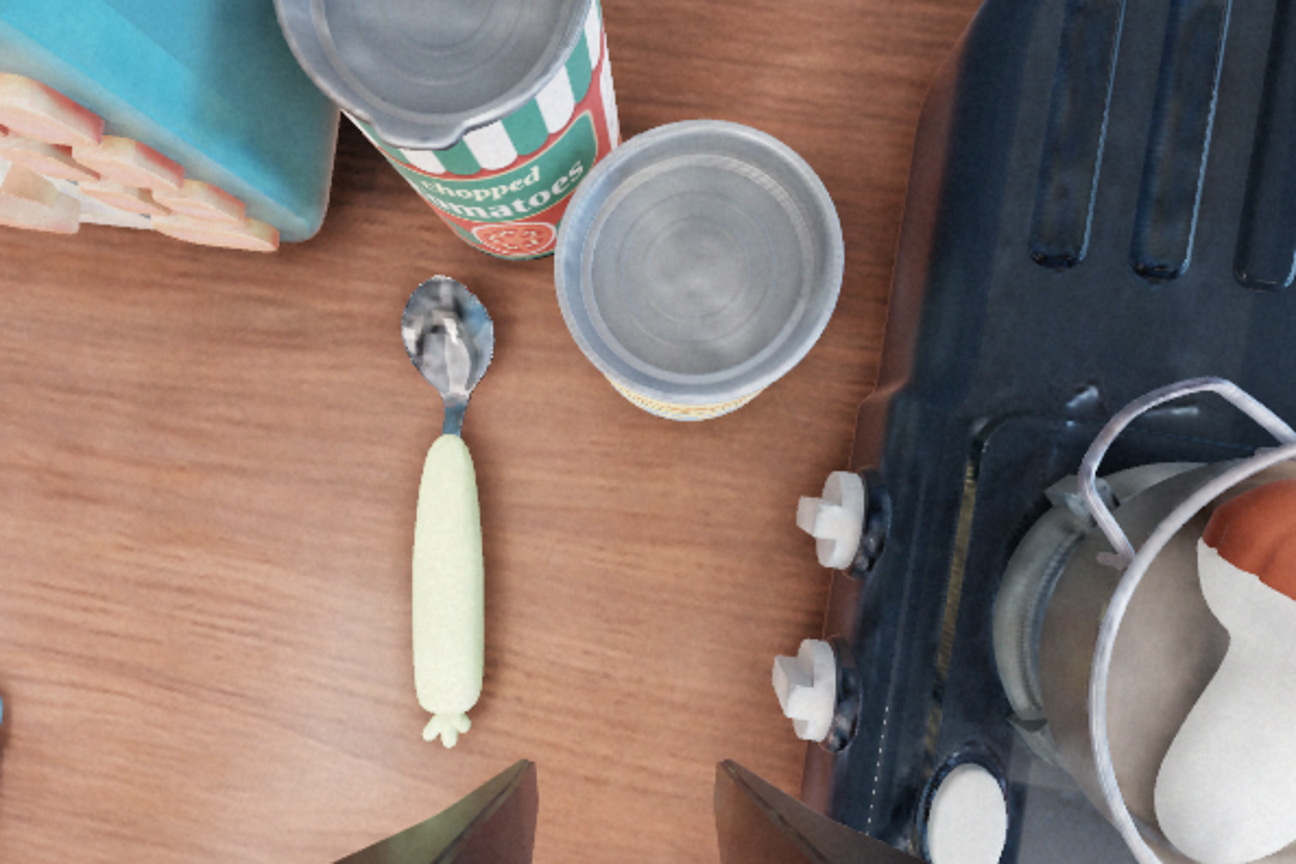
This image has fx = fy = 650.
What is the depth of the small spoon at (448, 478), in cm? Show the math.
True size ≈ 14.7 cm
Edges: (448, 277), (448, 748)
Size in the image = 748 - 277 = 471 px
Depth = focal length × true size / size in the image = 650 × 14.7 / 471 = 20.3 cm
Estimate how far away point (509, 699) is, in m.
0.215
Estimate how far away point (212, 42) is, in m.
0.139
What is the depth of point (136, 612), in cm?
22.6
